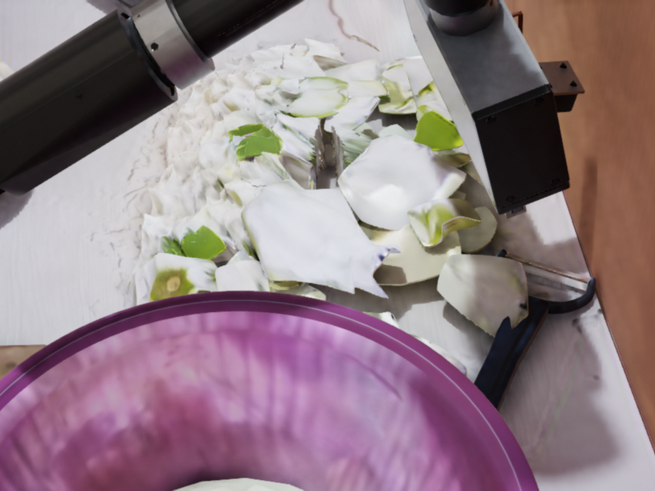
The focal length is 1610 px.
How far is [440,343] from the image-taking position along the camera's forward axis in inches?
39.13

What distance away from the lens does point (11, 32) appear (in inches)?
46.69

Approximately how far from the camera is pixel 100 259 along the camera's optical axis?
1.047 metres

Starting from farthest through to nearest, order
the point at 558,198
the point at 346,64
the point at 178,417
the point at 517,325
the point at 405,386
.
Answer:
the point at 346,64
the point at 558,198
the point at 517,325
the point at 178,417
the point at 405,386

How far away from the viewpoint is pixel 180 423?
91.0 cm

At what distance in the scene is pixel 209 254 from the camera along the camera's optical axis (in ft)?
3.314

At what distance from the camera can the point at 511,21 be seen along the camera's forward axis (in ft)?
2.855

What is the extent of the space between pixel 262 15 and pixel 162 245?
0.295m

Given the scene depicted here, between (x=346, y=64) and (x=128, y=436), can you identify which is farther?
(x=346, y=64)

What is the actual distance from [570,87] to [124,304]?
313 millimetres

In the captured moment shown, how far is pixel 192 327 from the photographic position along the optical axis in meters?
0.874

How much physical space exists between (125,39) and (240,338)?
0.652 feet

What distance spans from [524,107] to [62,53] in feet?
0.789

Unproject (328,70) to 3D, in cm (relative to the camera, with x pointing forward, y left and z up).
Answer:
(113.1, -0.1, 12.3)

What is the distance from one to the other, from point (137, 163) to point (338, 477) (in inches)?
11.84

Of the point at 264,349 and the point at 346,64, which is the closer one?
the point at 264,349

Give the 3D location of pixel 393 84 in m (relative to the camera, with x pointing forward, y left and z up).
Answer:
(1.122, -0.046, 0.112)

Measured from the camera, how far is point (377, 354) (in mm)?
856

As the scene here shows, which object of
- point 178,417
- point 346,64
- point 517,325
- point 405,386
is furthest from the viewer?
point 346,64

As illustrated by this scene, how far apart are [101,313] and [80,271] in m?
0.039

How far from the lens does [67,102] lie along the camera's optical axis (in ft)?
2.503

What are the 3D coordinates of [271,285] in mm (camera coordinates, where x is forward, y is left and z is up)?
(999, 35, -25)

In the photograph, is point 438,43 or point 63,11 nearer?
point 438,43
